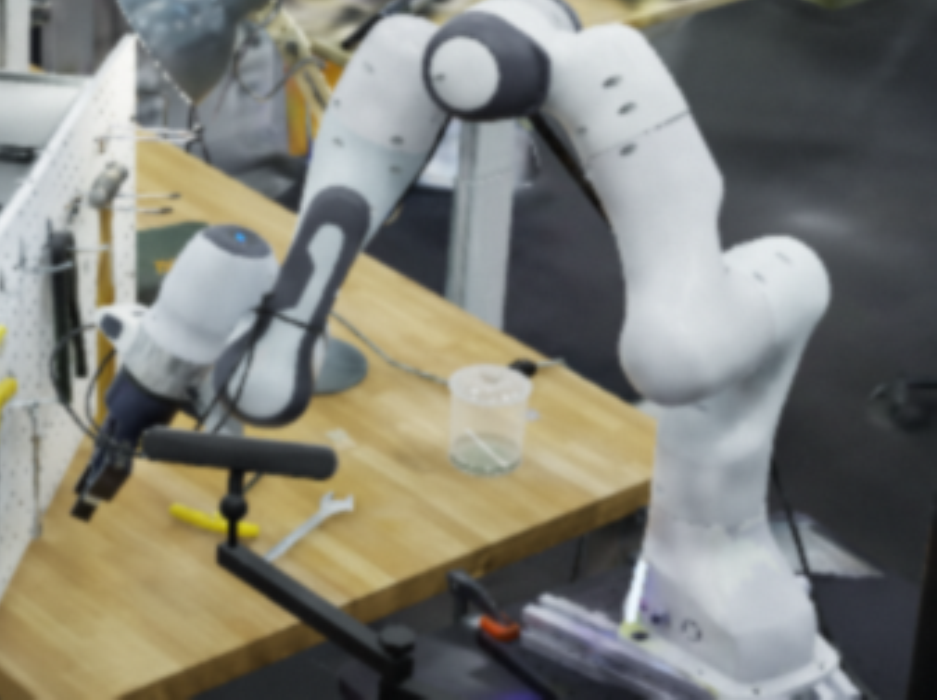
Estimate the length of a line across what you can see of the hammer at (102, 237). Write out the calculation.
Real size ≈ 15.3 cm
Edge pixels: (97, 299), (109, 164)
Size in pixels = √((109 - 97)² + (299 - 164)²) = 136 px
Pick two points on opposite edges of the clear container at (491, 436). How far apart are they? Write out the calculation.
Real size ≈ 8.0 cm
Edge pixels: (450, 433), (522, 439)
Size in pixels = √((522 - 450)² + (439 - 433)²) = 72 px
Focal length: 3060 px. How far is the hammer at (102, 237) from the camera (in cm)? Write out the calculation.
Distance = focal length × real size / size in pixels = 3060 × 15.3 / 136 = 344.2 cm
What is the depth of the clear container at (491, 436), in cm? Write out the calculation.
Distance = focal length × real size / size in pixels = 3060 × 8.0 / 72 = 340.0 cm
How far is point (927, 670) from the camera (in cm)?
229.0
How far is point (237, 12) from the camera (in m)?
3.459
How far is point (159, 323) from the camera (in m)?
3.070
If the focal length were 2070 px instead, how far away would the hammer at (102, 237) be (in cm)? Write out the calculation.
Distance = focal length × real size / size in pixels = 2070 × 15.3 / 136 = 232.9 cm
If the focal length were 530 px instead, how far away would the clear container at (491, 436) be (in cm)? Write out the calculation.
Distance = focal length × real size / size in pixels = 530 × 8.0 / 72 = 58.9 cm
